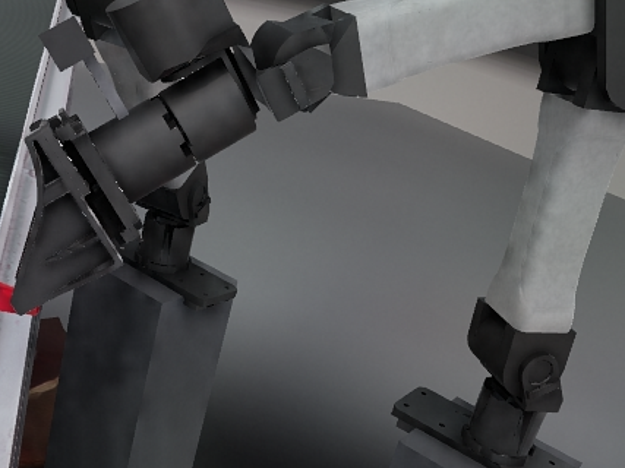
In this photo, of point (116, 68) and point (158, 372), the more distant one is point (158, 372).
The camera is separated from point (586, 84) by 62.1 cm.
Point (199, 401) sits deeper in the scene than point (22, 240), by 26.2 cm.
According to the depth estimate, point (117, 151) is 52.9 cm from the camera.
